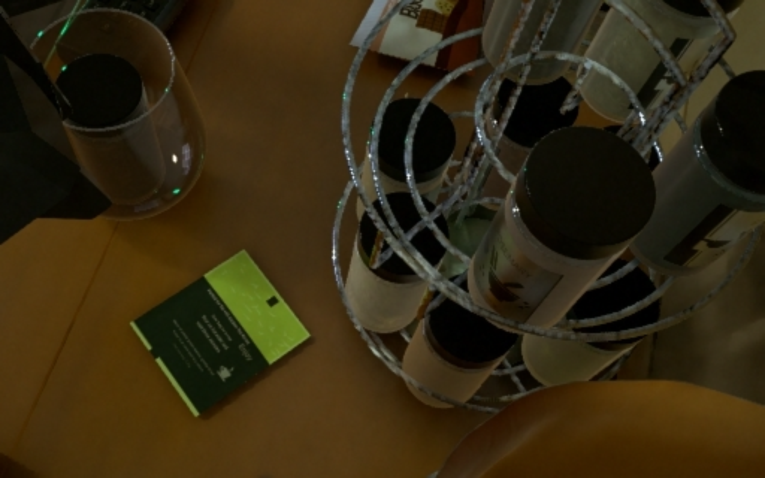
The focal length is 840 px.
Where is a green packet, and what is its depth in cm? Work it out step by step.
Pixel: (199, 345)
Edges: (163, 370), (276, 290)
Size in pixels = sqrt((276 - 163)^2 + (370 - 290)^2) = 138 px
True size: about 7.5 cm
Depth = focal length * true size / size in pixels = 840 * 7.5 / 138 = 45.7 cm
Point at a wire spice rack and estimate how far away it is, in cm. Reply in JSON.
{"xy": [468, 214], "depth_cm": 50.1}
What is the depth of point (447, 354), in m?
0.374
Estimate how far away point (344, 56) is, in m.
0.553
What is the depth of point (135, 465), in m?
0.436
